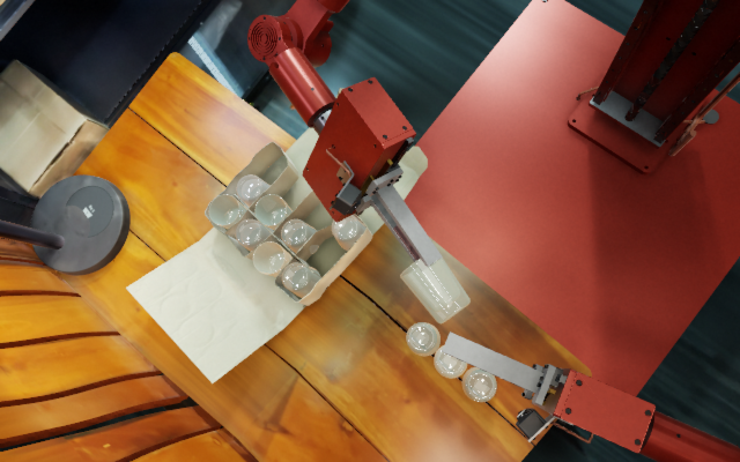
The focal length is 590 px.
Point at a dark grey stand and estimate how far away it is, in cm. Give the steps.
Position in the image: (83, 221)
Edge pixels: (36, 253), (123, 196)
Size in the image = √((123 - 36)² + (253 - 196)²) = 104 px
Actual size ≈ 17.1 cm
Depth = focal length × actual size / size in the image = 590 × 17.1 / 104 = 97.0 cm
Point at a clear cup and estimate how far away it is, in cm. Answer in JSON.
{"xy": [422, 337], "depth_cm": 82.0}
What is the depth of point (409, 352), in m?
0.882
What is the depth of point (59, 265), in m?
0.970
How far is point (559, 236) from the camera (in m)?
1.050
